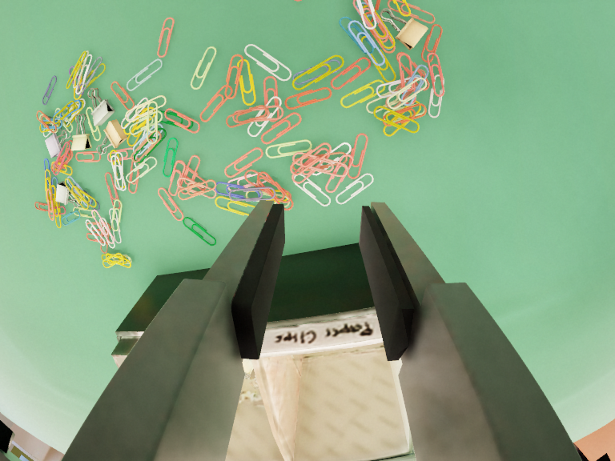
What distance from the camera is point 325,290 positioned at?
0.490 feet

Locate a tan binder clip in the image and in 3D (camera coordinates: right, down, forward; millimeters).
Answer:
(414, 34), at (60, -110, 127)

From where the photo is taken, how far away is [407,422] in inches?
5.20

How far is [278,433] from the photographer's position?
13.2cm

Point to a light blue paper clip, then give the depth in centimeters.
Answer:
[373, 44], 13.3 centimeters

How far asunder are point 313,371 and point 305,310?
0.101 m

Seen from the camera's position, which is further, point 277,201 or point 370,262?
point 277,201

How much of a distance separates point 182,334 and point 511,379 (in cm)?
3.5

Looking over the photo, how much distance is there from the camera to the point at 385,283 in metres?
0.050

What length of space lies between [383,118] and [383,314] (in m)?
0.131

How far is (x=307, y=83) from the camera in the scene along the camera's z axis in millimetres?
147

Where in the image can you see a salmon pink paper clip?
[317,159]

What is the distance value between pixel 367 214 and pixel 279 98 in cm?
10.8

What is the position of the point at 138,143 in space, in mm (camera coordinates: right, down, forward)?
(-111, -57, 160)

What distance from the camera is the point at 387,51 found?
13.6 cm

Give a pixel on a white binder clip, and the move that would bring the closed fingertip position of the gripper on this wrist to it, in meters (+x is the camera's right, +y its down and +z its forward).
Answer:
(106, 107), offset (-0.140, -0.081, 0.065)

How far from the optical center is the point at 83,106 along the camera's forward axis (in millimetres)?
149

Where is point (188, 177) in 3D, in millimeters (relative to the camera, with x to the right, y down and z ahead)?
(-77, -35, 173)

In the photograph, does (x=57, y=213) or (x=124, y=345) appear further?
(x=57, y=213)

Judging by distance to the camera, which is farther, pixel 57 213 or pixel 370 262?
pixel 57 213

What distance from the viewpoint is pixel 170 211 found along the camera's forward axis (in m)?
0.183
